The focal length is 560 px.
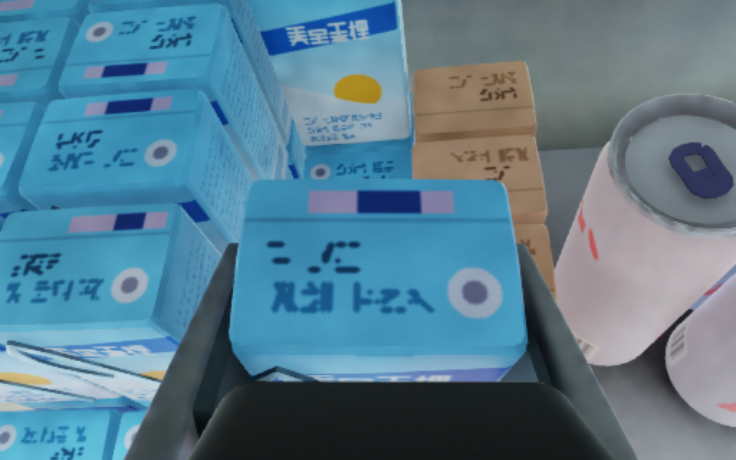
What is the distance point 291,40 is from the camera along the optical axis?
20.5cm

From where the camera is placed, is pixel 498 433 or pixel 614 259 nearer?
pixel 498 433

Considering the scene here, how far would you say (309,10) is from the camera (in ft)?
0.632

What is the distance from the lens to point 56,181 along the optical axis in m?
0.158

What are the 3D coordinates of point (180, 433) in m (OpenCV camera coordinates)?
(-0.026, 0.029, 0.078)

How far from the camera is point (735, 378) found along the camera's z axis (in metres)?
0.217

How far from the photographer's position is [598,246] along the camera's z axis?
19.3cm

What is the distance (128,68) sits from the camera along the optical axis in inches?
6.95

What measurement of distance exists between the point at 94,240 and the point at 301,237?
74mm

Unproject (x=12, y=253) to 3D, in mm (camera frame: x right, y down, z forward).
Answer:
(-94, 6, 148)

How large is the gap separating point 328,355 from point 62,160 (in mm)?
114

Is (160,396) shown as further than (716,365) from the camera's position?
No

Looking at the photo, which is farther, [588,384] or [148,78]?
[148,78]

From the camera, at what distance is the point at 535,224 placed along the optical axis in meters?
0.205

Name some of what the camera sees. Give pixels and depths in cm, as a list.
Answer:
- tan drink carton (452, 112): 23.5 cm

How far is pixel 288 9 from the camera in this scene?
0.192 m

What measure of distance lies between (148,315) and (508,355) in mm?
86

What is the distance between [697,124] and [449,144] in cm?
8.7
